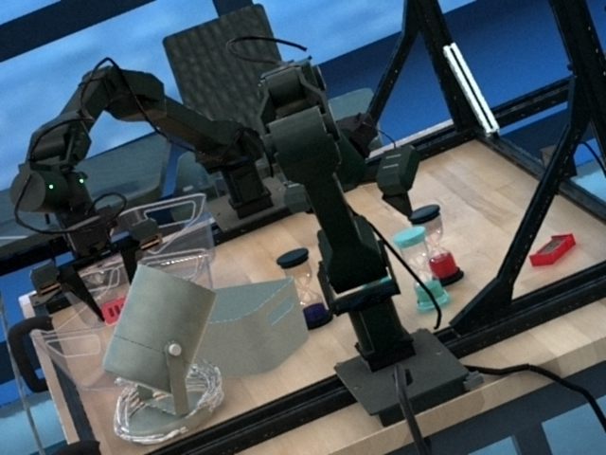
foreground pick, the grey-green cylinder at x=163, y=322 vs the spot at pixel x=135, y=201: the grey-green cylinder at x=163, y=322
depth at the spot at pixel x=556, y=224: 3.28 m
the spot at pixel x=194, y=335 / the grey-green cylinder at x=163, y=322 distance: 0.05 m
depth reading for the red digital timer at x=558, y=249: 3.13 m
Euclidean the red digital timer at x=558, y=249–the spot at pixel x=276, y=276: 0.54 m
deeper object, the spot at pixel x=281, y=191 vs the spot at pixel x=42, y=278: the spot at pixel x=281, y=191
the spot at pixel x=556, y=224 ↔ the spot at pixel x=135, y=201 distance: 1.19 m
3D dist the spot at pixel x=587, y=241 to the spot at pixel x=281, y=191: 0.81 m
